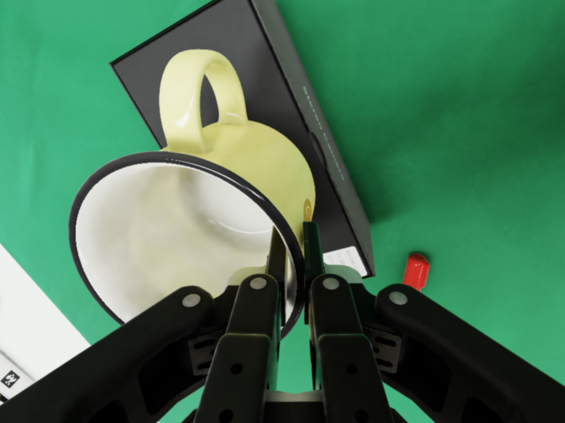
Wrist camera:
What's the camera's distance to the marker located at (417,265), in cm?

Its depth is about 28.0 cm.

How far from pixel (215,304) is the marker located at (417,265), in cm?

About 23.1 cm, straight-line.

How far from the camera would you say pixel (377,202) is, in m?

Roughly 0.277 m.

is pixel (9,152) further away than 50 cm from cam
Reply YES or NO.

NO

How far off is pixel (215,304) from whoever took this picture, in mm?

Roughly 98 mm from the viewpoint.

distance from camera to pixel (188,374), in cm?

Estimated at 9.8 cm.

